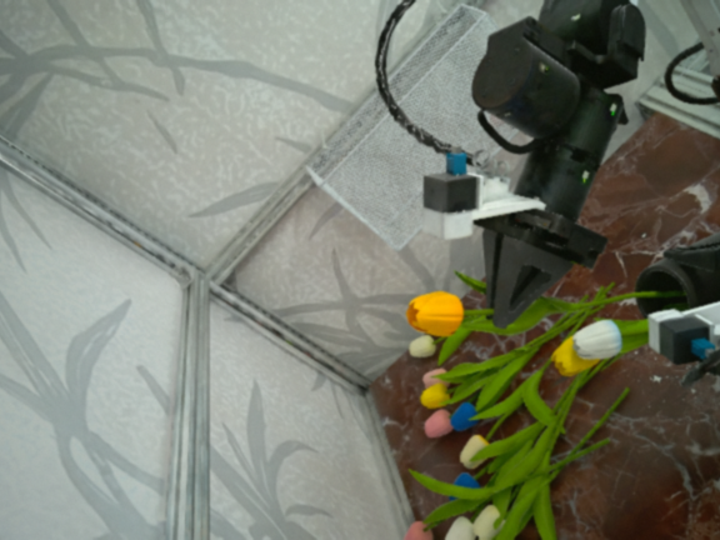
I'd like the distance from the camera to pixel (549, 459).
825 mm

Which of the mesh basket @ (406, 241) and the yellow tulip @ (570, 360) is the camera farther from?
the mesh basket

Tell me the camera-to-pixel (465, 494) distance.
833 mm

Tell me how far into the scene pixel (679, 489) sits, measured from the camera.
693 mm

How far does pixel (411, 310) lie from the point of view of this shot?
514 mm

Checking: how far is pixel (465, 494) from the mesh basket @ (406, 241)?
388 mm

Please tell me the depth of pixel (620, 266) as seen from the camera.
935 mm

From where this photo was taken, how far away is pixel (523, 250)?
505 mm

